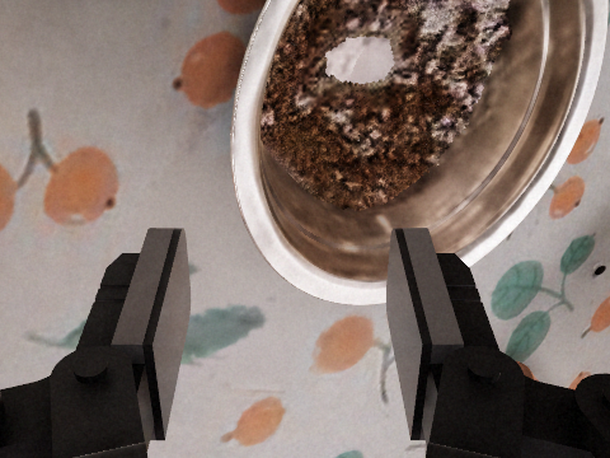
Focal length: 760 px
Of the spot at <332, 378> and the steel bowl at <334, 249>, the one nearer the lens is the steel bowl at <334, 249>.
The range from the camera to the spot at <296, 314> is twelve inches.
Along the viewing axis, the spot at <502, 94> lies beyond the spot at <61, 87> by two inches.
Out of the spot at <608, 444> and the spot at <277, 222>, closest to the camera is the spot at <608, 444>.
